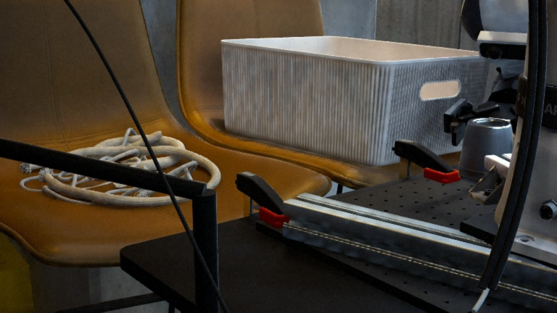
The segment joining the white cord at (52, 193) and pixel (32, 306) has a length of 95.8 cm.
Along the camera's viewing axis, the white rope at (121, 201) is 114.3 cm out.
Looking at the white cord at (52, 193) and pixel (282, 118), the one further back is pixel (282, 118).
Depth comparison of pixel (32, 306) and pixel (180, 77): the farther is pixel (32, 306).
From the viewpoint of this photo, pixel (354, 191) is 105.6 cm away.
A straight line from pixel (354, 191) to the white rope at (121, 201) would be 32.6 cm long.
